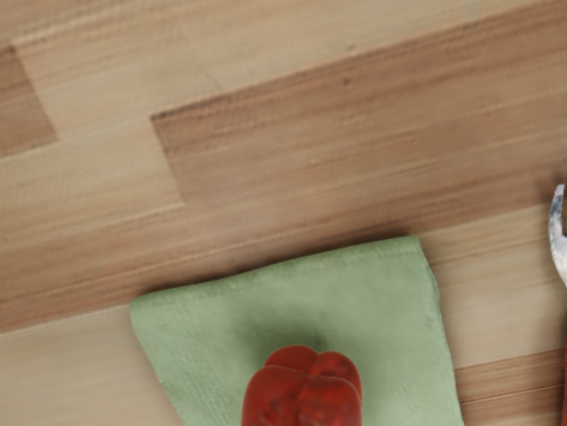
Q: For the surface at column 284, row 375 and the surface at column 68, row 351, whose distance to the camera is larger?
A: the surface at column 68, row 351
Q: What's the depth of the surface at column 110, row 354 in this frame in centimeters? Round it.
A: 15 centimetres
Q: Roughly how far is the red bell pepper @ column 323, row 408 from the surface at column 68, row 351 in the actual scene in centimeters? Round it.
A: 11 centimetres
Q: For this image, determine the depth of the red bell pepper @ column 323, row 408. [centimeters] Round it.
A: 9 centimetres
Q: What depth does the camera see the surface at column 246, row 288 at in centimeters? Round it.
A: 12 centimetres
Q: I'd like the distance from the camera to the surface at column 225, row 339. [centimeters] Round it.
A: 13 centimetres
